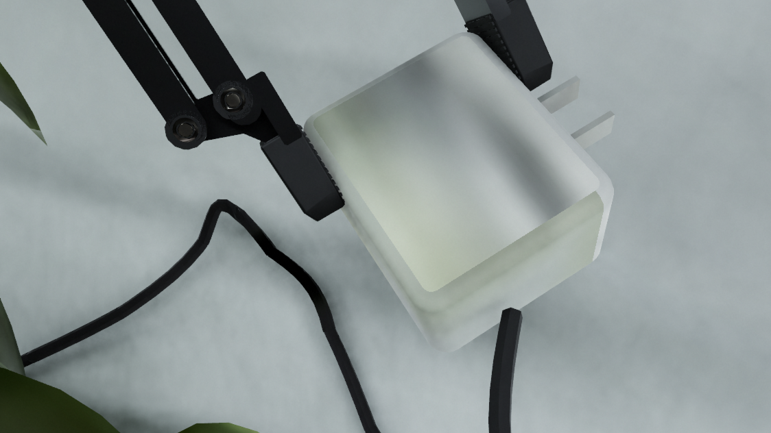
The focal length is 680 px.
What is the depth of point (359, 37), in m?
0.285
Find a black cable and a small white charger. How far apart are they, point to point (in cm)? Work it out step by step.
Black cable: pixel (215, 214), depth ≈ 23.0 cm
Small white charger: pixel (459, 210), depth ≈ 13.0 cm
Difference in the image plane ≈ 8.0 cm
Depth difference = 23.0 - 13.0 = 10.0 cm
Straight-line distance = sqrt(difference in the image plane^2 + depth difference^2) = sqrt(8.0^2 + 10.0^2) = 12.8 cm
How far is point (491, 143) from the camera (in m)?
0.136
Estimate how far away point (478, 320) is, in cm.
13.9
